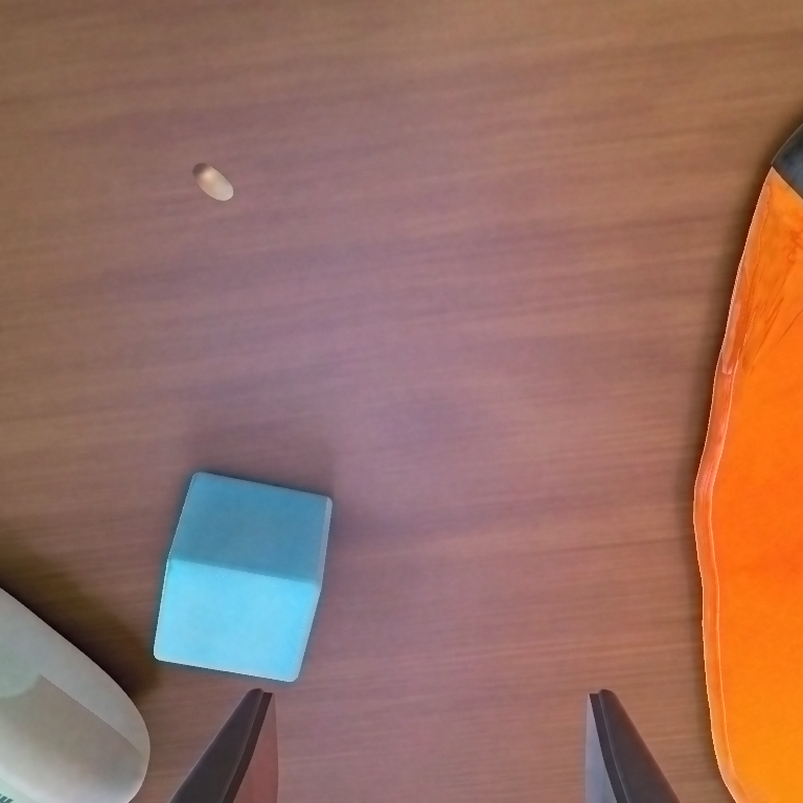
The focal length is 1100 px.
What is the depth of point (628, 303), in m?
0.170
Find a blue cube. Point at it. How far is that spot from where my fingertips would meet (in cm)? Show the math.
Where the fingertips would meet: at (431, 737), depth ≈ 12.2 cm
Blue cube: at (264, 536), depth ≈ 17.7 cm
Ahead = object depth - fingertip depth = 17.7 - 12.2 = 5.5 cm
Right of the fingertips ≈ -2.8 cm
Down from the fingertips ≈ -1.5 cm
Total distance = sqrt(ahead^2 + right^2 + down^2) = sqrt(5.5^2 + (-2.8)^2 + (-1.5)^2) = 6.4 cm
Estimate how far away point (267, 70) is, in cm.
14.9
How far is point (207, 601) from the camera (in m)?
0.173
